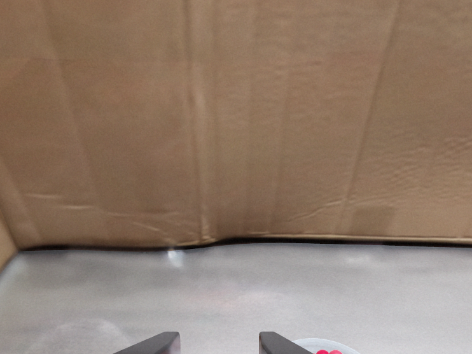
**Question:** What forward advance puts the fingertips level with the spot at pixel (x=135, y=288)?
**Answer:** Around 33.0 cm

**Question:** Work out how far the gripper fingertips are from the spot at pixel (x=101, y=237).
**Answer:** Around 38.1 cm

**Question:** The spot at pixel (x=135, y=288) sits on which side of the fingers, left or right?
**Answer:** Left

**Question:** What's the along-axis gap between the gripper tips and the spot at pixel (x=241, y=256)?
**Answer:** Around 36.8 cm

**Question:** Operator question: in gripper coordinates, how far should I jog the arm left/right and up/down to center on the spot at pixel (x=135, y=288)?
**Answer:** 10.8 cm left, 7.9 cm down

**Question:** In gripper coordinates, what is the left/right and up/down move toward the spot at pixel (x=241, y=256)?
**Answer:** 0.4 cm right, 5.2 cm down

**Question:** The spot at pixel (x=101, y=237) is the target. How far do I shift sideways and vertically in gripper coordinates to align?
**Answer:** 14.9 cm left, 2.7 cm down

